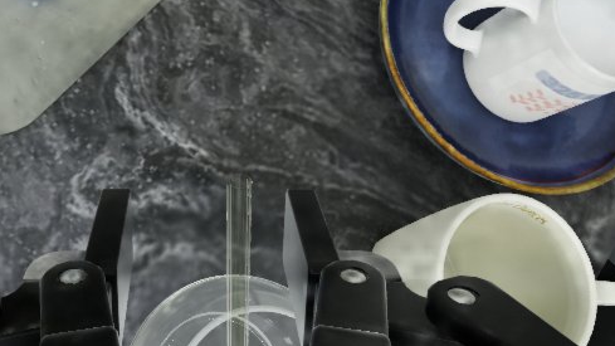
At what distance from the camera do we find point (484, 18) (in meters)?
0.527

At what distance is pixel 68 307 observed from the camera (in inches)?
4.44

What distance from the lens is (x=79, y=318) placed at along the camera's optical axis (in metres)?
0.110

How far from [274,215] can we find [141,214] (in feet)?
0.290

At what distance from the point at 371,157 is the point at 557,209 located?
0.147 metres

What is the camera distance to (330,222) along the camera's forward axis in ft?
1.523

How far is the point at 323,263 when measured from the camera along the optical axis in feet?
0.455

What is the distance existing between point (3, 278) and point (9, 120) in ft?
0.645

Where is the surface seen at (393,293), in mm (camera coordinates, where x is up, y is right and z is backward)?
(-23, 15, -136)

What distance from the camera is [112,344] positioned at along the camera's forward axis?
0.099 metres

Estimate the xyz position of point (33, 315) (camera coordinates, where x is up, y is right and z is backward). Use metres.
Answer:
(-0.026, -0.050, -0.119)

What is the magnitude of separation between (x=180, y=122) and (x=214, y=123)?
0.076 feet

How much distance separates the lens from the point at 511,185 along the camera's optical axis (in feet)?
1.577

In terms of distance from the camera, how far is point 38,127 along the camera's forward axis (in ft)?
1.326

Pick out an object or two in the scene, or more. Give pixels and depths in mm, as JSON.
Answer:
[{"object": "clear straw", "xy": [235, 191], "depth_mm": 269}]
